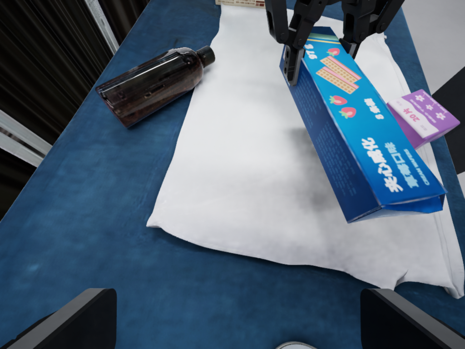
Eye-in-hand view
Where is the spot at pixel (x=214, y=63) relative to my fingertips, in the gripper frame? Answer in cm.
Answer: In the tool frame, the offset from the fingertips to the spot at pixel (x=214, y=63) is 3.6 centimeters left, 26.5 centimeters up and 31.5 centimeters forward.
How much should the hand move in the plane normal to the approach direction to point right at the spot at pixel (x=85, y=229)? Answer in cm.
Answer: To line the gripper up with the spot at pixel (x=85, y=229) in its own frame, it should move 19.0 centimeters left and 2.0 centimeters down.
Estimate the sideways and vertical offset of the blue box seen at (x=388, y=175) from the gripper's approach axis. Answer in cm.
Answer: It's 11.0 centimeters right and 4.6 centimeters up.
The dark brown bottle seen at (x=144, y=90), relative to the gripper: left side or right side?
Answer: Easy: left.
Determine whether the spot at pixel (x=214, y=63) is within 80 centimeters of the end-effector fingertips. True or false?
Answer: true
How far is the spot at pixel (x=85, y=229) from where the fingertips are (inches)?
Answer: Close to 10.7 inches.
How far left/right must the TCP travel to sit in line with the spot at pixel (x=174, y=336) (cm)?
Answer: About 6.2 centimeters left, I think.
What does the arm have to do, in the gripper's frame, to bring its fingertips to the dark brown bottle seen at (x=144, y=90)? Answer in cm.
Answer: Move 12.8 centimeters left, 17.1 centimeters up and 21.9 centimeters forward.
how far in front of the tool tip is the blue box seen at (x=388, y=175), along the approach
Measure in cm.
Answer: That'd be 7.8 centimeters.
